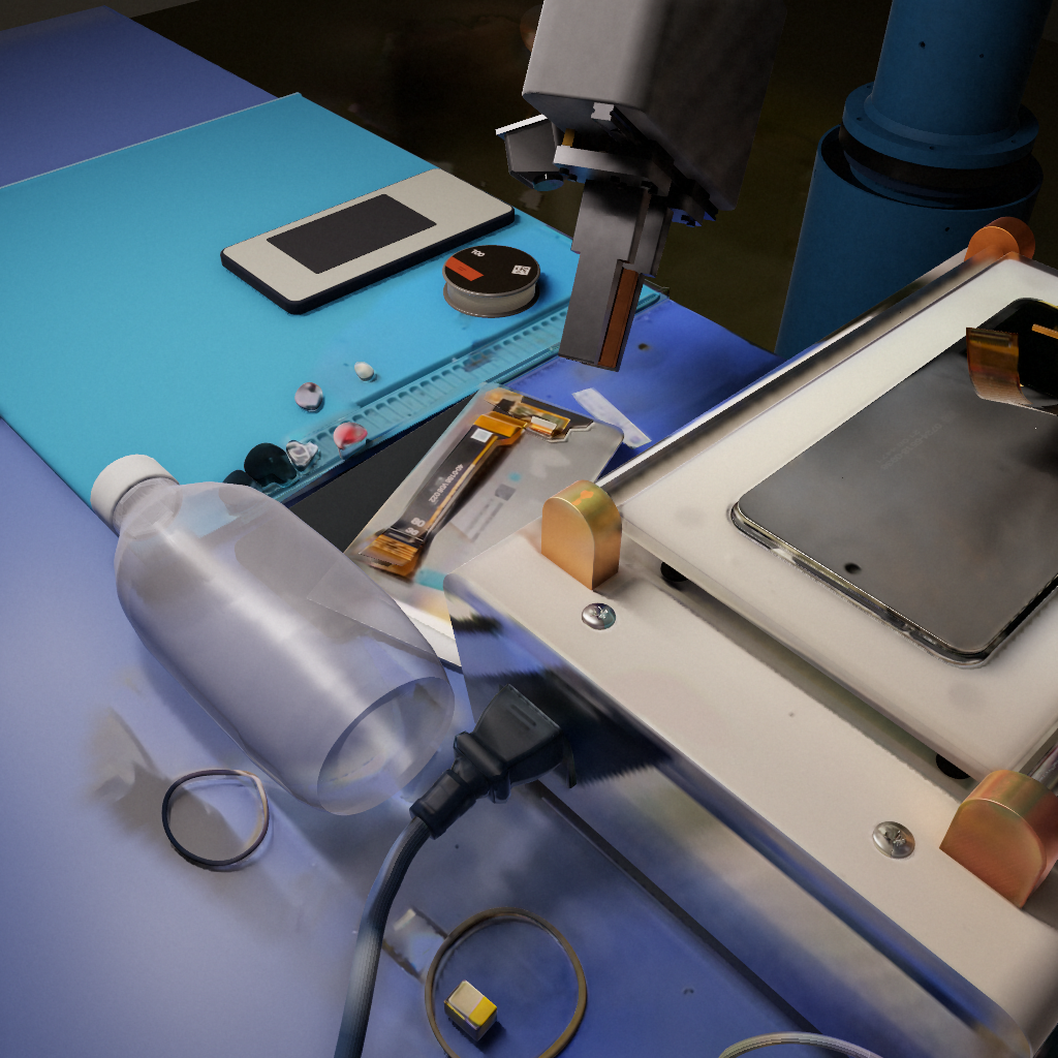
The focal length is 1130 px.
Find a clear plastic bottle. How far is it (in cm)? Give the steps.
Position in the image: (275, 581)
Endpoints: (199, 706), (347, 558)
Span in pixels = √((347 - 199)² + (706 - 558)²) = 209 px
Real span ≈ 6.6 cm
Depth = focal length · real span / span in pixels = 1130 · 6.6 / 209 = 35.7 cm
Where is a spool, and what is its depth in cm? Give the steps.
Position in the image: (483, 285)
Endpoints: (446, 281), (537, 281)
Span in pixels = 537 - 446 = 91 px
Real span ≈ 4.5 cm
Depth = focal length · real span / span in pixels = 1130 · 4.5 / 91 = 55.9 cm
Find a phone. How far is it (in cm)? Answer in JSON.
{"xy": [311, 281], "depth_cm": 57.5}
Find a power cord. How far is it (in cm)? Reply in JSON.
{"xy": [485, 771], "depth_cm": 31.1}
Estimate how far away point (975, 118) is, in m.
0.77
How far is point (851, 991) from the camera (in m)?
0.27
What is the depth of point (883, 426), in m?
0.32
